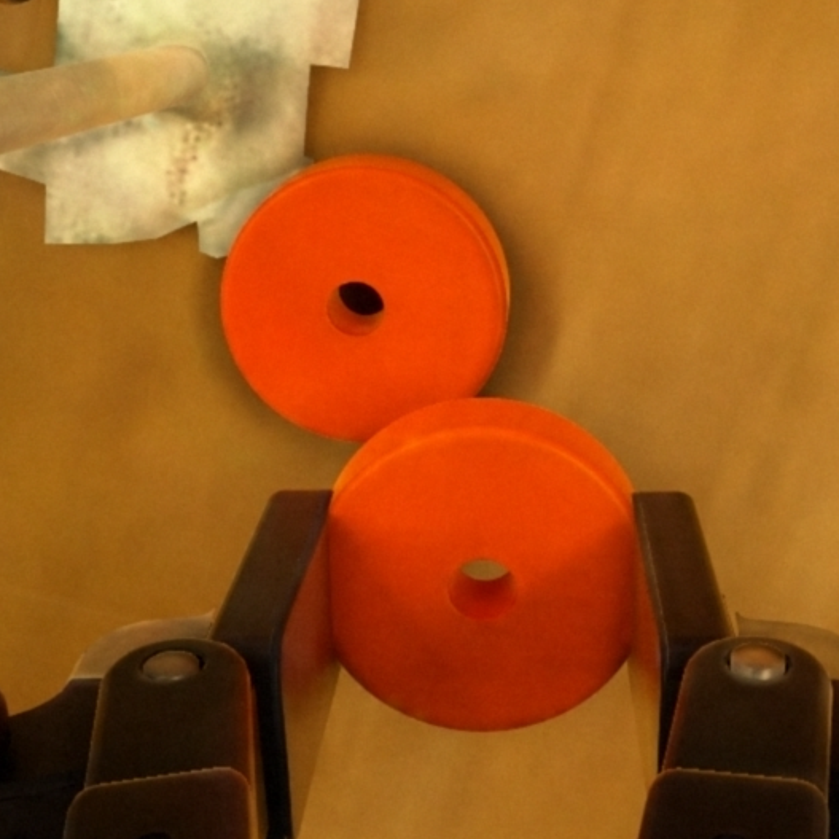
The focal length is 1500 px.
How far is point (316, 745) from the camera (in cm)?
15.1
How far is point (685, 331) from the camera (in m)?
0.202
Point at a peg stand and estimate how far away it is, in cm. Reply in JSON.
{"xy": [150, 86], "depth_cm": 17.2}
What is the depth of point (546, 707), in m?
0.166
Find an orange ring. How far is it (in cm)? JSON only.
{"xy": [456, 626], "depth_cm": 16.2}
